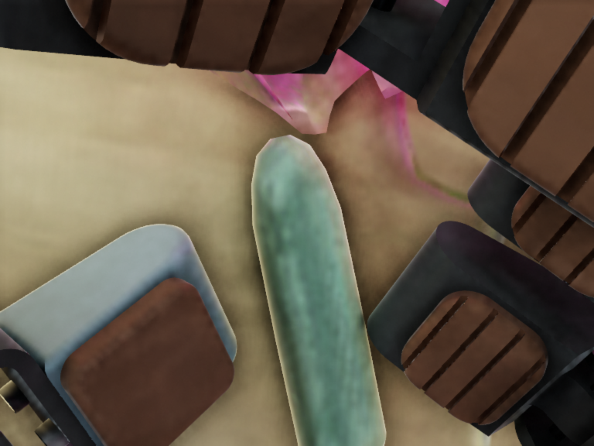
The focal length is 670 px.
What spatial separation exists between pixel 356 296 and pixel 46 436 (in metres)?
0.045

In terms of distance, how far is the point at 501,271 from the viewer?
0.293 feet

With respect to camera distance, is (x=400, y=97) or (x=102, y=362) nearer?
(x=102, y=362)

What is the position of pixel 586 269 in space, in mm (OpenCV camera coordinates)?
(33, 5, 77)

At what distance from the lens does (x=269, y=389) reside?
4.29 inches

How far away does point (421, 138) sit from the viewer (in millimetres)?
112

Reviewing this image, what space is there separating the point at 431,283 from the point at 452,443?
0.042m

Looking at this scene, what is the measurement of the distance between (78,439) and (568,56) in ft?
0.219

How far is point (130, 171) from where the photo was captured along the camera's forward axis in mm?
102

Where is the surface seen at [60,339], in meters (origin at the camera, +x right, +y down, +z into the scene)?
(-0.026, 0.013, 0.075)

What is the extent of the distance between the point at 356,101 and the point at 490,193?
0.109ft

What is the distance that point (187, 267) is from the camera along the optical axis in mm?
84

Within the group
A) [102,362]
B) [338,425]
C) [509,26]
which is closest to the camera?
[509,26]

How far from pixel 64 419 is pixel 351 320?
4.1 cm

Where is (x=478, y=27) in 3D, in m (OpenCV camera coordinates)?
(0.010, -0.011, 0.039)

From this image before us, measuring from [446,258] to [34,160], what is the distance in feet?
0.199

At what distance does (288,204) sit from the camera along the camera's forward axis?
0.308 ft

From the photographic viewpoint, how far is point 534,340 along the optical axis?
0.272 feet

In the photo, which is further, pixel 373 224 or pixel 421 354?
pixel 373 224

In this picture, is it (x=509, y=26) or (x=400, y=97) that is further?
(x=400, y=97)

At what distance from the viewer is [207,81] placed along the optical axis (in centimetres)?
10.4

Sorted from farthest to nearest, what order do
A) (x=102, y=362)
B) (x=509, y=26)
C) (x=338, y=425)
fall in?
(x=338, y=425) → (x=102, y=362) → (x=509, y=26)

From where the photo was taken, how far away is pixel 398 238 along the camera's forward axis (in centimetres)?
11.2
